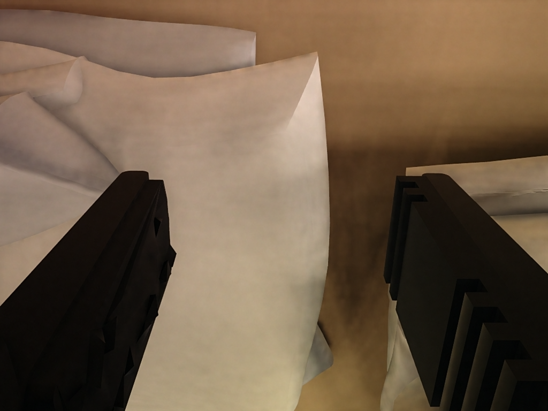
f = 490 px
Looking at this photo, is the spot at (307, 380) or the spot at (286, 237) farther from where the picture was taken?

The spot at (307, 380).

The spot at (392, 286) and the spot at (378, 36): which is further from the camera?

The spot at (378, 36).

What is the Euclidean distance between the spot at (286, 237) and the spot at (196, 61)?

Approx. 3.4 cm.

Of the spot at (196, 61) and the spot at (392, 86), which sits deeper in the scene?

The spot at (392, 86).

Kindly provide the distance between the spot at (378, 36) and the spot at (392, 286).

Approx. 7.1 cm.

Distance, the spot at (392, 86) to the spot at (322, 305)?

Approx. 8.3 cm.

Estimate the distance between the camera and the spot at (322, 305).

Approx. 17.2 cm.

